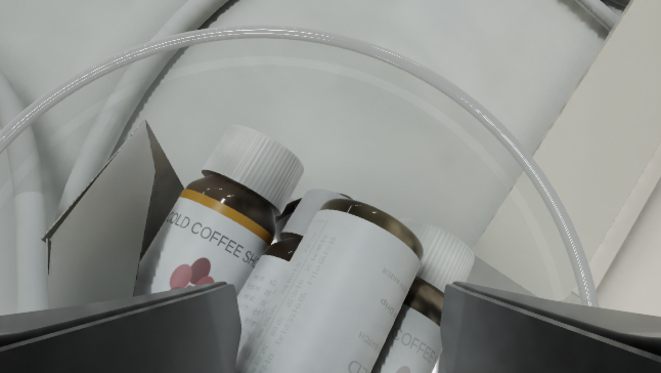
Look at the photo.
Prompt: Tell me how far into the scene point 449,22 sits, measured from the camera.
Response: 8.6 inches from the camera.

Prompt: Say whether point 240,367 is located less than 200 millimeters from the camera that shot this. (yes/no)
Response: yes

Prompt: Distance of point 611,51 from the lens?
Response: Depth: 6.8 inches.

